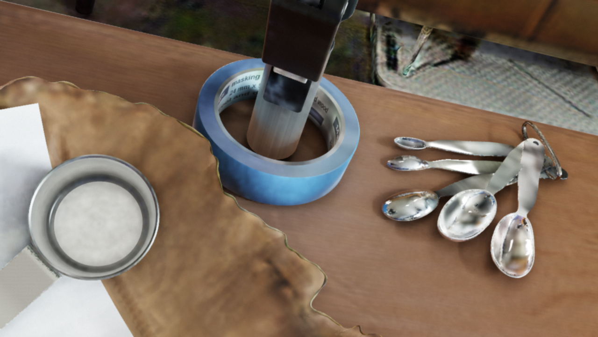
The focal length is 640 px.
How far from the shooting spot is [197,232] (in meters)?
0.289

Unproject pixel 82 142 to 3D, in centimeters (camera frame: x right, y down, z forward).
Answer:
(-10.1, -1.2, 30.0)

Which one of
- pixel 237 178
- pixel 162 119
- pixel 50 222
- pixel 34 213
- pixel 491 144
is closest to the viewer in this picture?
pixel 34 213

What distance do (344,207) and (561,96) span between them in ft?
3.070

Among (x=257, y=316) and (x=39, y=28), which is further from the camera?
(x=39, y=28)

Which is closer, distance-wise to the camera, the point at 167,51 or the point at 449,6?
the point at 167,51

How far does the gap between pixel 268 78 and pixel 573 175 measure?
23.7 cm

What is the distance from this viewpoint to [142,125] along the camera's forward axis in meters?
0.306

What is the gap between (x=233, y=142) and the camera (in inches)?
13.46

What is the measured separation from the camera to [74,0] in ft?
3.402

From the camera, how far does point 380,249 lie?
0.353 m

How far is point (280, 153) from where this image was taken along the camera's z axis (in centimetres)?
37.1

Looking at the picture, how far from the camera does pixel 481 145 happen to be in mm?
425

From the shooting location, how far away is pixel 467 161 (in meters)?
0.414

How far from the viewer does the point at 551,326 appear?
0.350 meters

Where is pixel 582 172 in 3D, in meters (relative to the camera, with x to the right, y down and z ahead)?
(0.195, 0.002, 0.440)

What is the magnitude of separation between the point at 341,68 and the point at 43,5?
49.3 centimetres

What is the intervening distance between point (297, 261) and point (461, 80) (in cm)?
91.0

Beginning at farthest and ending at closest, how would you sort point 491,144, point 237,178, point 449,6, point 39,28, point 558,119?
point 558,119 → point 449,6 → point 491,144 → point 39,28 → point 237,178

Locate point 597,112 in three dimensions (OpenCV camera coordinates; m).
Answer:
(0.544, -0.102, 1.166)

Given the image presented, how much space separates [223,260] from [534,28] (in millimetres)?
832

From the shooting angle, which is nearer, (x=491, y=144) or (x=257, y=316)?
(x=257, y=316)

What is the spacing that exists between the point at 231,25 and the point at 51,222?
0.855 metres
